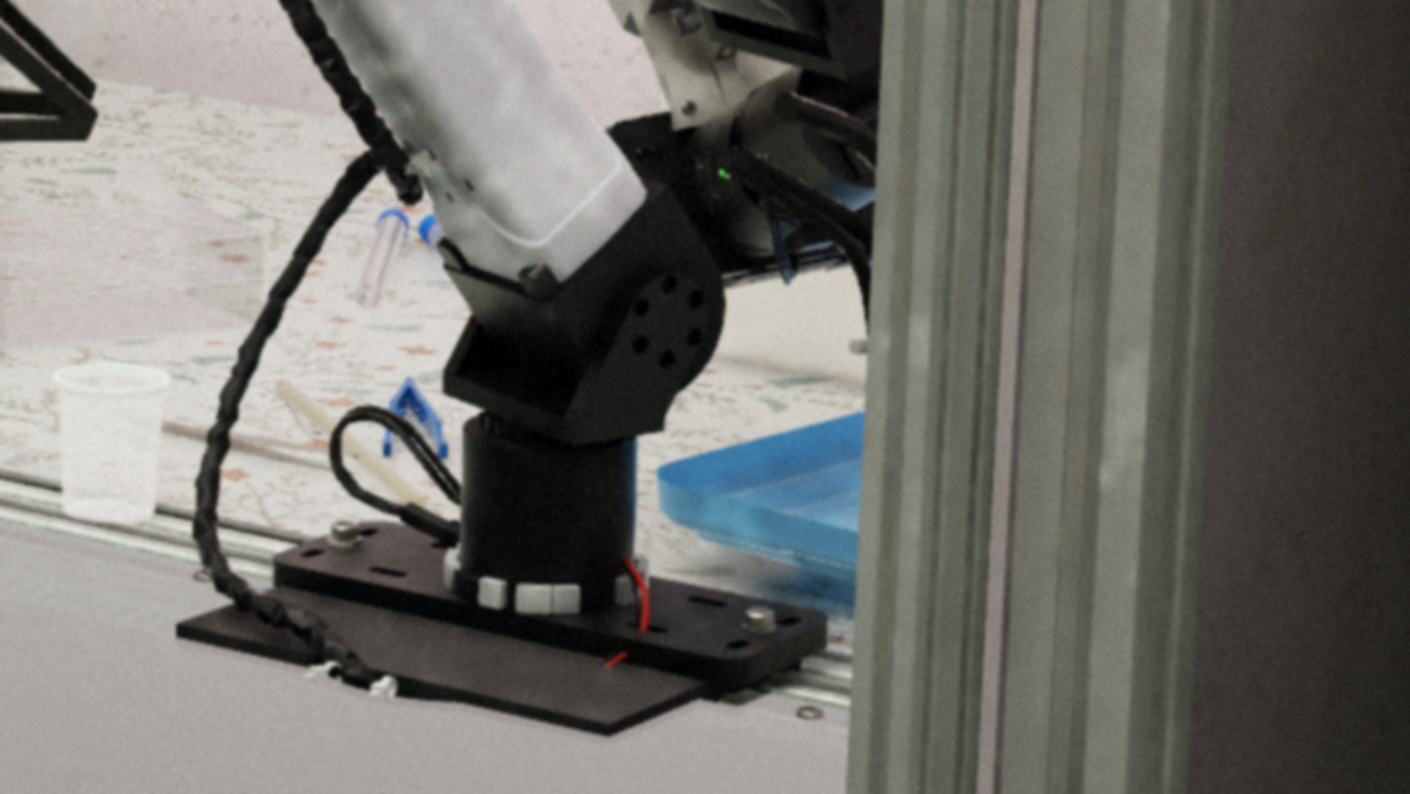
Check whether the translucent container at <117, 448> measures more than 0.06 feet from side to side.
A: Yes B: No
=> A
